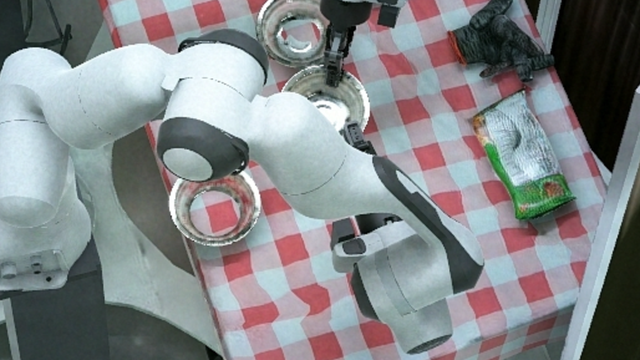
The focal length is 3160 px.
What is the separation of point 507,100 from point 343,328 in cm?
43.6

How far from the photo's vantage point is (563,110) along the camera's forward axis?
473.6 centimetres

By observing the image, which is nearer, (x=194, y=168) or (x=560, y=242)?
(x=194, y=168)

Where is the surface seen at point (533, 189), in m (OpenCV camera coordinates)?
(0.313, 0.015, 4.647)

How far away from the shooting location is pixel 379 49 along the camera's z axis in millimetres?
4768

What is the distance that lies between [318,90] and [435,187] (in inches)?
8.99

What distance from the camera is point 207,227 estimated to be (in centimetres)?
464.2

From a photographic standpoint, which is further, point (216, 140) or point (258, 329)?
point (258, 329)

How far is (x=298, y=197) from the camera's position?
4129 mm

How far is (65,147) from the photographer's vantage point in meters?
4.291

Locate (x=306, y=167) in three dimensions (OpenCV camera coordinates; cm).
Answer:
(-1.7, -1.6, 409.1)

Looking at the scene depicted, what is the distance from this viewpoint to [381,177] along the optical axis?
416.1 centimetres

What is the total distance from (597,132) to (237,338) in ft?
3.159

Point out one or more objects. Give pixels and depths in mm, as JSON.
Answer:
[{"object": "dark grey glove", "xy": [512, 46], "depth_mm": 4750}, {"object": "steel bowl", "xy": [249, 204], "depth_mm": 4633}]

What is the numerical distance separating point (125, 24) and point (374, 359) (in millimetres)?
650

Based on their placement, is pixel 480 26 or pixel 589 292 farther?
pixel 480 26

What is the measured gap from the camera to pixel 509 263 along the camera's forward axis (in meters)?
4.633

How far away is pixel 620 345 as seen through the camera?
4808mm
